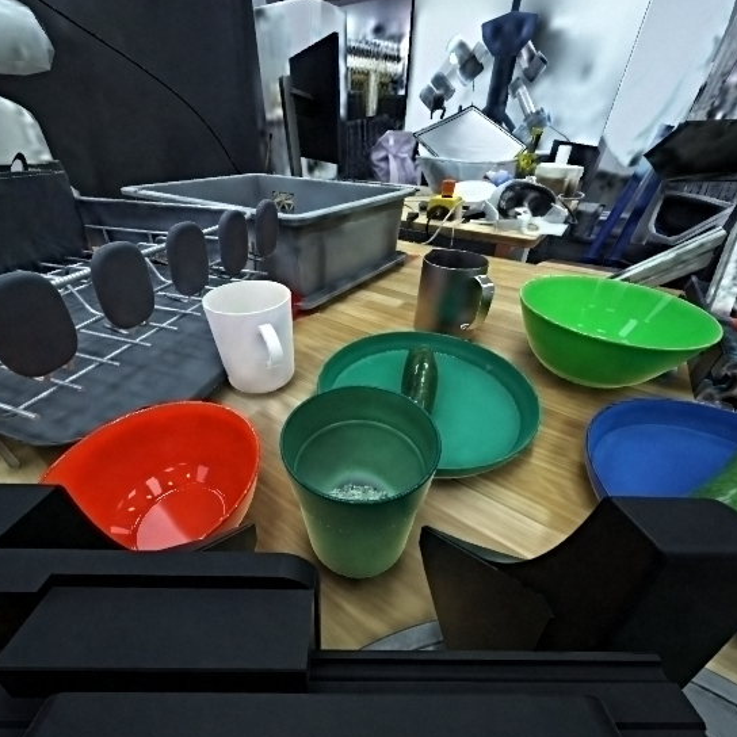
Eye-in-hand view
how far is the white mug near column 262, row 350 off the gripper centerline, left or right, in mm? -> left: 67 mm
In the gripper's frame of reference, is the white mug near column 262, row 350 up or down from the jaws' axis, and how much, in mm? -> up: 27 mm
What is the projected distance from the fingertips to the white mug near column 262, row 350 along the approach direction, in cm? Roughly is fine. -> 15 cm
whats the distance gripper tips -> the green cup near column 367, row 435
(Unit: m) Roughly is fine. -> 0.06 m
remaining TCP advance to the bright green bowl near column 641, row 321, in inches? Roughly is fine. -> 9 in
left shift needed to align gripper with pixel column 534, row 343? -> no
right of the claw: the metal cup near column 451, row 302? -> yes
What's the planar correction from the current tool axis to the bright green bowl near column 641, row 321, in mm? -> right: 309 mm / up: 27 mm
